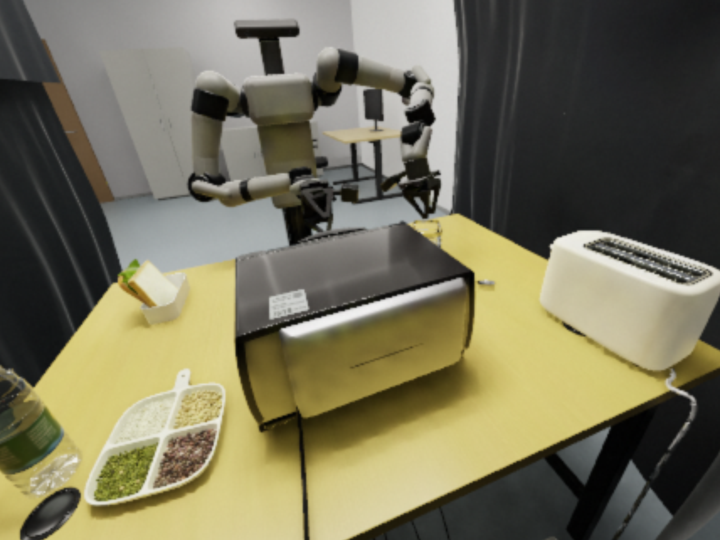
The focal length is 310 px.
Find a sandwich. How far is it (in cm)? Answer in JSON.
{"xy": [157, 288], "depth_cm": 74.5}
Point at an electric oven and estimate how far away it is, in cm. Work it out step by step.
Location: (382, 318)
Endpoints: (235, 348), (474, 274)
Size in the image = √((474 − 235)² + (348 − 274)²) = 250 px
Real size ≈ 34.9 cm
Distance = focal length × real size / size in the image = 310 × 34.9 / 250 = 43.3 cm
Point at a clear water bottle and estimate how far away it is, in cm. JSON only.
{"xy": [15, 428], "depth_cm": 36.6}
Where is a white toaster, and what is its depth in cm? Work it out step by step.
Location: (604, 270)
Endpoints: (609, 349), (645, 244)
Size in the image = √((645 − 609)² + (349 − 244)²) = 111 px
Real size ≈ 20.0 cm
Distance = focal length × real size / size in the image = 310 × 20.0 / 111 = 55.9 cm
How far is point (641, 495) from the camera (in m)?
0.561
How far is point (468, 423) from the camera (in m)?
0.457
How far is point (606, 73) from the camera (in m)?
1.038
